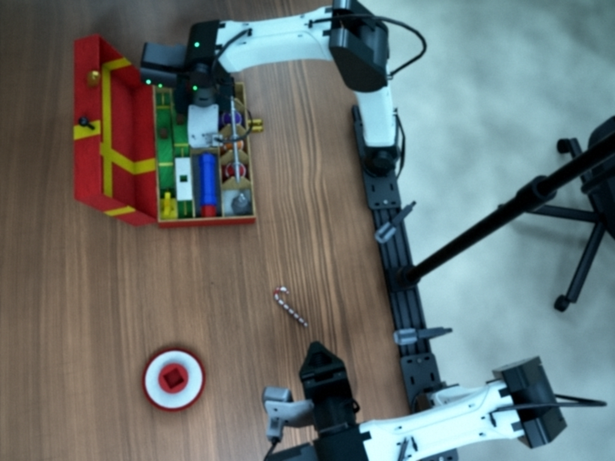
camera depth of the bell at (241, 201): 118 cm
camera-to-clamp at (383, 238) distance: 122 cm
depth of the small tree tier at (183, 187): 116 cm
